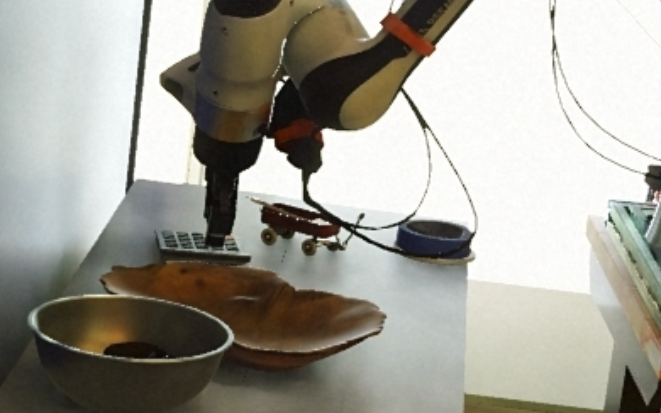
For the silver bowl near (192,335) versus the red wagon near (329,234), closer to the camera is the silver bowl.
The z-distance from the camera to point (29,412) is 2.10 metres.
Point (365,258) lies at roughly 2.75 metres from the camera.
